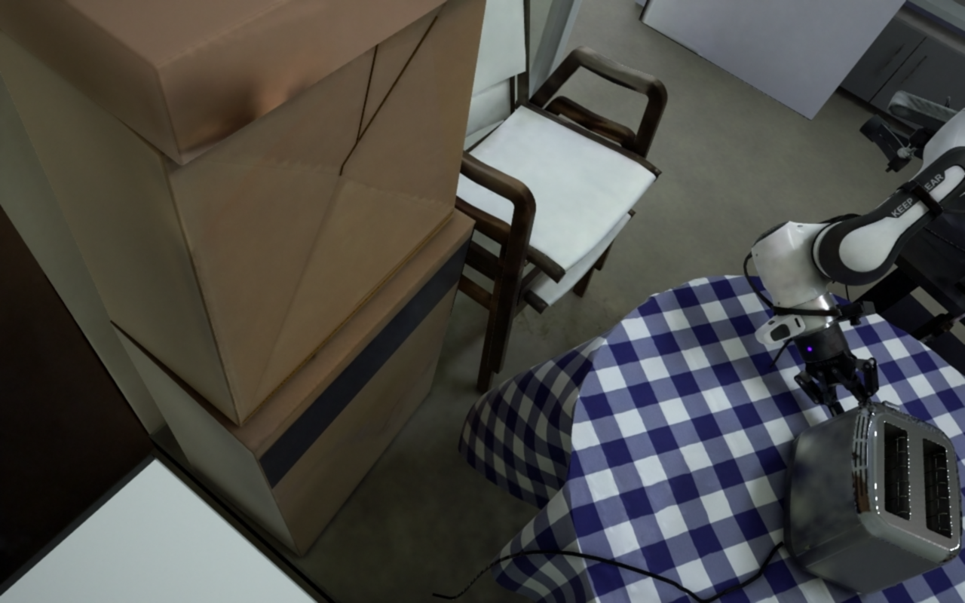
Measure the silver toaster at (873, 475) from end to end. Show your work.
True size ≈ 27.8 cm
Endpoints: (873, 401), (873, 593)
Size in pixels = 593 - 401 = 192 px
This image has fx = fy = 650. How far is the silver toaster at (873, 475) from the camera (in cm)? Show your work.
Distance from the camera = focal length · true size / size in pixels = 650 · 27.8 / 192 = 94.1 cm
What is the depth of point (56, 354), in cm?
111.8
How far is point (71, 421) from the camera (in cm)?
126.7
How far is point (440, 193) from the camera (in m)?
1.10
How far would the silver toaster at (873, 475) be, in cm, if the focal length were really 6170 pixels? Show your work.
Distance from the camera = focal length · true size / size in pixels = 6170 · 27.8 / 192 = 893.4 cm
